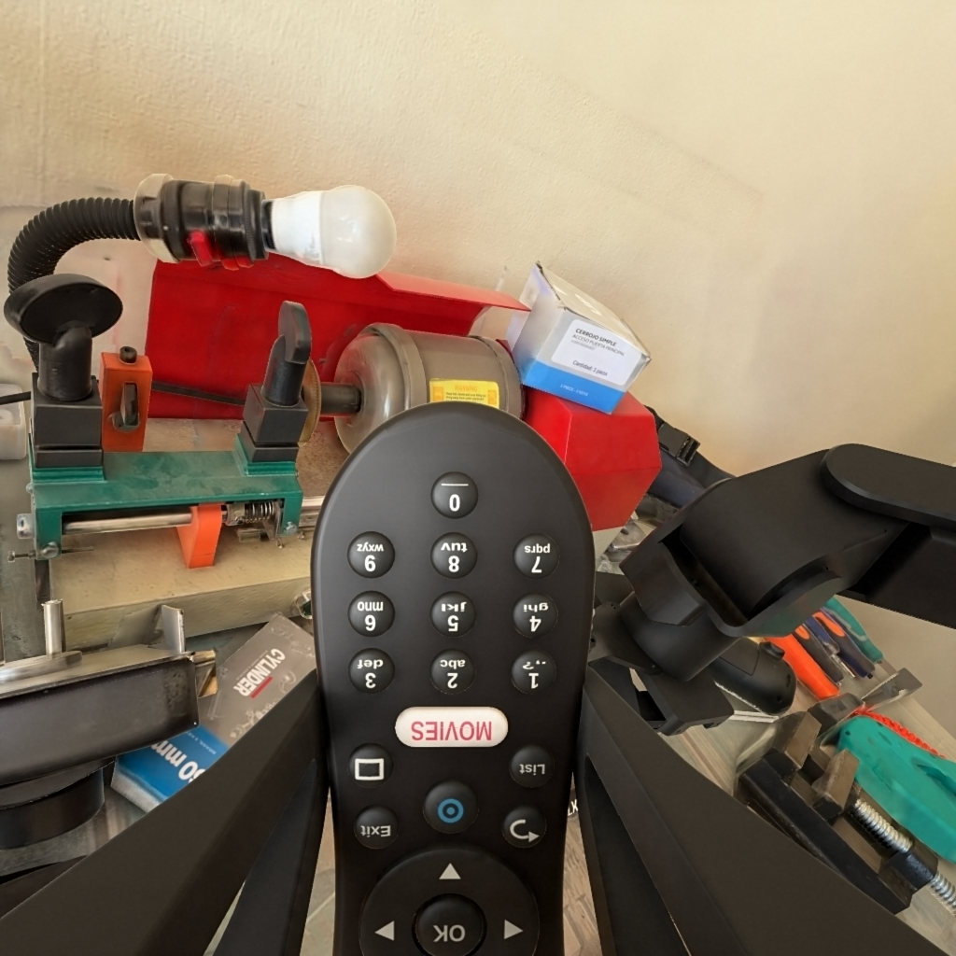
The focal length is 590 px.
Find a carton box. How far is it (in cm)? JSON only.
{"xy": [556, 337], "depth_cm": 44.6}
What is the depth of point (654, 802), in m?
0.065
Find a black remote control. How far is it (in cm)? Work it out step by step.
Location: (456, 722)
Opposite edges: (317, 678), (585, 678)
Size in pixels = 585 - 317 = 268 px
True size ≈ 4.3 cm
Depth = focal length · true size / size in pixels = 590 · 4.3 / 268 = 9.5 cm
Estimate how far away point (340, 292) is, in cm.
44.7
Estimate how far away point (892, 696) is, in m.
0.629
